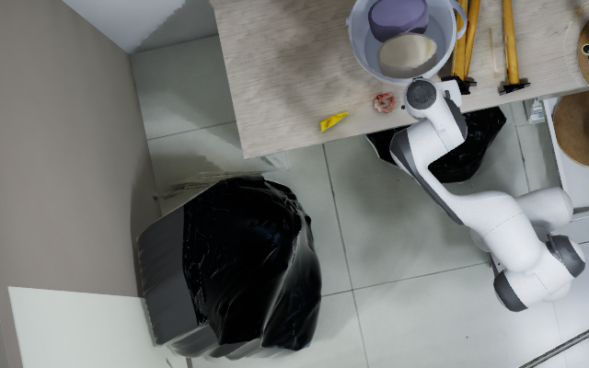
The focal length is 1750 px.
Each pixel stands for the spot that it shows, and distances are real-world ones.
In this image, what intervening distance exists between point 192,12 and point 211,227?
709mm

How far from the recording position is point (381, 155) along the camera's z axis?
541.3 cm

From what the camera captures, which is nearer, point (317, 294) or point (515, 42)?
point (515, 42)

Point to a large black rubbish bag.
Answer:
(204, 274)

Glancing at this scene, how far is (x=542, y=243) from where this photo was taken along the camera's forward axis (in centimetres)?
392.1

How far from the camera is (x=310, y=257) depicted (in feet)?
16.956

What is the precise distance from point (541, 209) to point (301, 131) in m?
0.773

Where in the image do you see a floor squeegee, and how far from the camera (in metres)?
(571,343), 5.322 metres

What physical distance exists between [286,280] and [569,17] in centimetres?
112.0

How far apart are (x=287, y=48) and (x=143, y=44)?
848 millimetres

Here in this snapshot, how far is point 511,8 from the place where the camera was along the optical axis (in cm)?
464.0

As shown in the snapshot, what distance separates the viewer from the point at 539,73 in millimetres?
4644

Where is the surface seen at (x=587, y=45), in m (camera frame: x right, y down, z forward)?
(0.709, -0.335, 4.229)

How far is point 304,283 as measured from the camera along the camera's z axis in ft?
16.928

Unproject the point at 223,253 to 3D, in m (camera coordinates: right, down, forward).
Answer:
(-0.196, 0.191, 4.797)

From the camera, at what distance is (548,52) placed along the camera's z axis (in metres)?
4.646

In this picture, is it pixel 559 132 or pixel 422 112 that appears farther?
pixel 559 132

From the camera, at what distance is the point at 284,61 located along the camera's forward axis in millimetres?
4708
